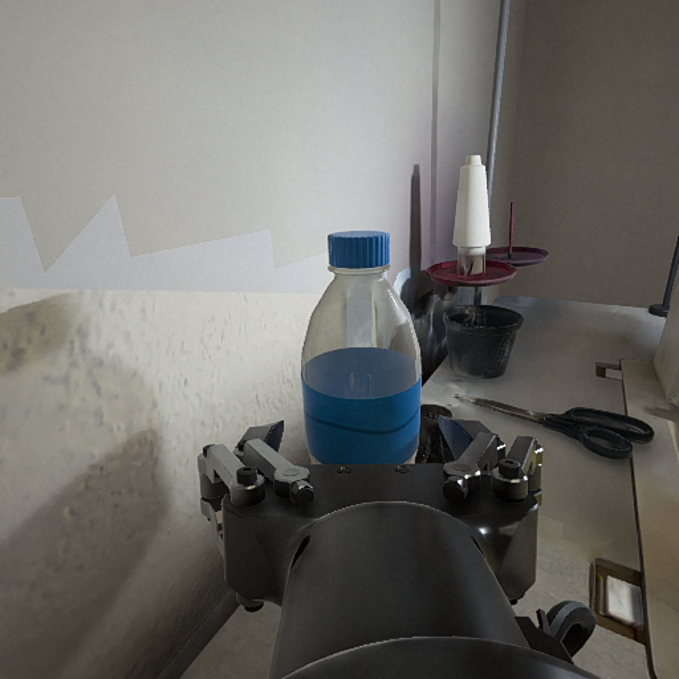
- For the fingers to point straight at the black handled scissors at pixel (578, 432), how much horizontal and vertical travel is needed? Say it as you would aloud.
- Two hundred twenty-four millimetres right / sixty-three millimetres down
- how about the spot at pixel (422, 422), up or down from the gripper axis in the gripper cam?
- Down
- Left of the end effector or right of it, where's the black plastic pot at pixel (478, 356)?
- Right
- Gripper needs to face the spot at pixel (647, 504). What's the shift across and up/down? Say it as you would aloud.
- Two hundred thirty-six millimetres right / ninety-five millimetres down
